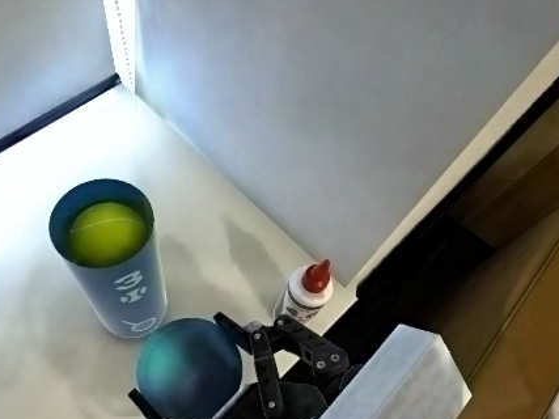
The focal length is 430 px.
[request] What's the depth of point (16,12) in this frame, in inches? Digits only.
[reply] 16.7
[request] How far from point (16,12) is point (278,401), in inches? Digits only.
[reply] 17.7
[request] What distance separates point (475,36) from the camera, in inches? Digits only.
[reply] 10.8
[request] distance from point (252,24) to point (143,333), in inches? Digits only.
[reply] 12.4
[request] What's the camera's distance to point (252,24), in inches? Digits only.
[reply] 15.3
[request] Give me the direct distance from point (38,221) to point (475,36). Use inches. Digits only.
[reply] 19.0
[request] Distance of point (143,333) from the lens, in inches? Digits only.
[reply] 16.8
